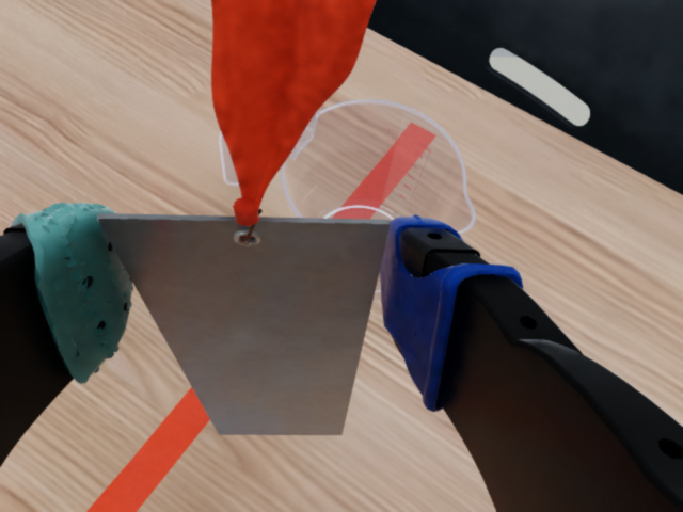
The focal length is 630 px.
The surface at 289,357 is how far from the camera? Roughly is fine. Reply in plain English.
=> Maybe 6 inches.
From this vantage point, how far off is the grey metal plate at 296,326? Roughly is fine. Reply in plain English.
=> Somewhere near 5 inches.
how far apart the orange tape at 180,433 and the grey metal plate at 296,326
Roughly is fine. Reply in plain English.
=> roughly 9 inches
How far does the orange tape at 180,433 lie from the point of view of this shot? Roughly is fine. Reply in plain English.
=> 13 inches or so.
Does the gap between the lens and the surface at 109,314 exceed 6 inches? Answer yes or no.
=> No
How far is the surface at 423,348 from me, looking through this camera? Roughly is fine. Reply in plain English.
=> I'd say 4 inches.
